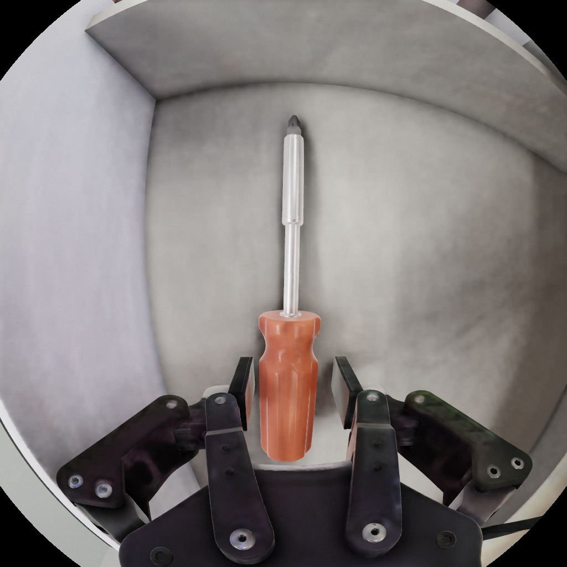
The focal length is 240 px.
Q1. Please determine how far apart the orange screwdriver at pixel 289,426 and pixel 505,206 are. Use a full sentence.
A1. The estimated distance from pixel 505,206 to the orange screwdriver at pixel 289,426 is 0.205 metres.

Q2. Is distance camera to pixel 165,197 smaller than 0.07 metres? (Y/N)
A2. N

Q3. depth of the orange screwdriver at pixel 289,426
Use a full sentence.
A3. The scene depth at the orange screwdriver at pixel 289,426 is 0.106 metres.

Q4. Estimate the camera's range to pixel 282,387. Use a full sentence.
A4. Relative to the camera, pixel 282,387 sits at a depth of 0.104 metres.

Q5. If I'm looking through this camera, how far away is pixel 304,59? Use a full sentence.
A5. The distance between the camera and pixel 304,59 comes out to 0.083 metres.

